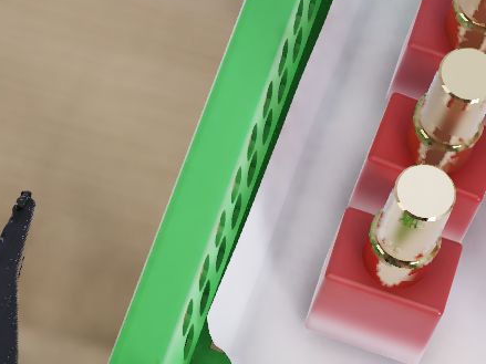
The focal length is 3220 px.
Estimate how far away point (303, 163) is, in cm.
87.3
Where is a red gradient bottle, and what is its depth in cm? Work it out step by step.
Location: (371, 325)
Endpoints: (323, 266), (444, 306)
Apparent size = √((444 − 323)² + (306 − 266)²) = 127 px
True size ≈ 3.2 cm
Depth = focal length × true size ÷ apparent size = 3220 × 3.2 ÷ 127 = 81.1 cm
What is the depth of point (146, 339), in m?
0.806
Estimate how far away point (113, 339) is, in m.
0.980
